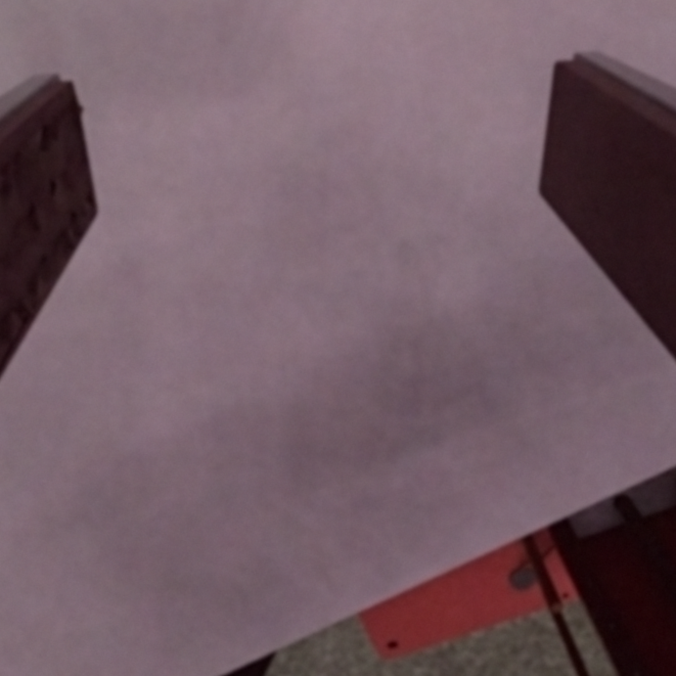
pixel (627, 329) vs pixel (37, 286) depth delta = 0.11 metres
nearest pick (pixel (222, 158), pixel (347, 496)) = Pixel (222, 158)
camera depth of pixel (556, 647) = 1.19 metres
